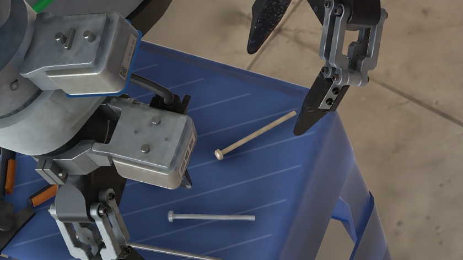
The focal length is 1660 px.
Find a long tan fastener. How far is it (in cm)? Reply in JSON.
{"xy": [237, 144], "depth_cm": 125.0}
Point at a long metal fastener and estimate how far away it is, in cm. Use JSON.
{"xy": [178, 253], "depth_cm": 120.4}
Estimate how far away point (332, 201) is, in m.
1.304
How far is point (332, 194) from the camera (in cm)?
130.2
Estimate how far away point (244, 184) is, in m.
1.242
